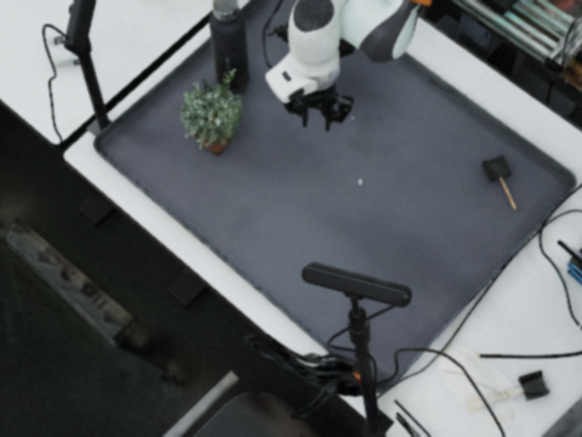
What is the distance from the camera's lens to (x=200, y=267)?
230.7 centimetres

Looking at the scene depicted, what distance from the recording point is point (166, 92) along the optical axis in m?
2.483

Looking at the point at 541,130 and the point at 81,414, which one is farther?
the point at 81,414

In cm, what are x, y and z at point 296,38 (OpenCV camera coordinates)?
(0.9, -30.2, 196.2)

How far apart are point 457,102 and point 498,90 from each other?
3.71 inches

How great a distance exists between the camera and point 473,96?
8.106 feet

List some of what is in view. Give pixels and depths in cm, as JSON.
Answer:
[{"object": "potted plant", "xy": [211, 120], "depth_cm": 233.8}, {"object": "black scoop", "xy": [498, 168], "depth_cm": 237.6}]

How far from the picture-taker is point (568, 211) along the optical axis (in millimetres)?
2320

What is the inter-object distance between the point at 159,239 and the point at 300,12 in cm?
61.4

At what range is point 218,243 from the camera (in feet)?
7.634

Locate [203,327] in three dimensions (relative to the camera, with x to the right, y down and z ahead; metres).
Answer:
(-0.225, 0.278, 2.994)

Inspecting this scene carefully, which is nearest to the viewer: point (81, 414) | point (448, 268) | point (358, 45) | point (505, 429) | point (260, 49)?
point (358, 45)

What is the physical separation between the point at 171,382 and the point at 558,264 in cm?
108.7

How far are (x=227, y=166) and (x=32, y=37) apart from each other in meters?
0.552

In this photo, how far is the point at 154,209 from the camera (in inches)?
93.12

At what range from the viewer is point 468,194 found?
2.366 m

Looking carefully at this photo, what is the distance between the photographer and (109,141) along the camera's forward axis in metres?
2.433

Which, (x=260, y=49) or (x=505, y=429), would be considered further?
(x=260, y=49)
